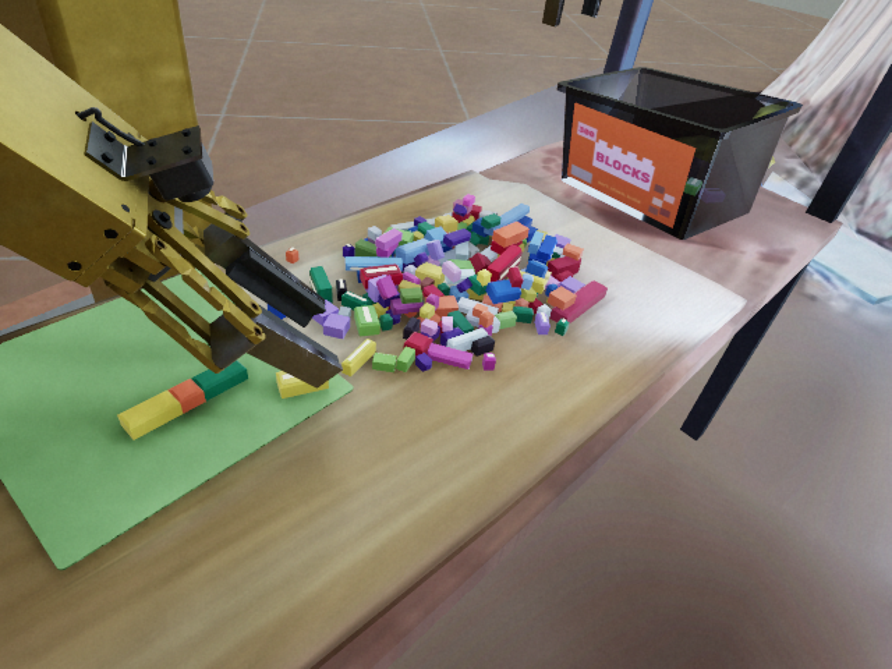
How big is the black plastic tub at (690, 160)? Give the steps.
True span ≈ 22.8 cm
Edges: (564, 130), (764, 176)
Span in pixels = √((764 - 564)² + (176 - 130)²) = 205 px
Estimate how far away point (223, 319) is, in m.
0.309
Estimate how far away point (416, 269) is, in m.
0.524
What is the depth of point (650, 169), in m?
0.632
